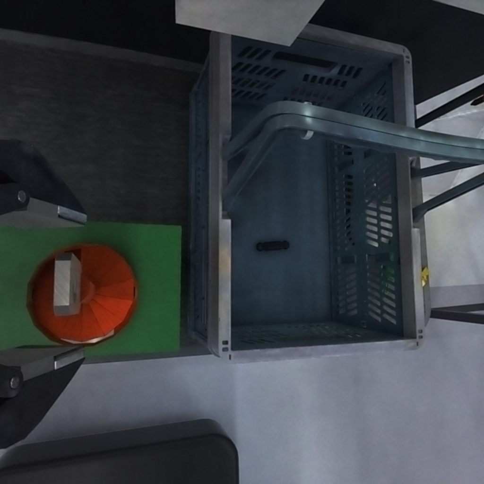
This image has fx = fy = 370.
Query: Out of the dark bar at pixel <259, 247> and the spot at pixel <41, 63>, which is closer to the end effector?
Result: the dark bar
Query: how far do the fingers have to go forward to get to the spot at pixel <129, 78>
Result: 25.2 cm
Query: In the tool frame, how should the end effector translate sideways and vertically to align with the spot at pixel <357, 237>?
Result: right: 18.7 cm, up: 5.2 cm
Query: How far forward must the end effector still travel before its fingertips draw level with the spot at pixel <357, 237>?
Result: 29.9 cm
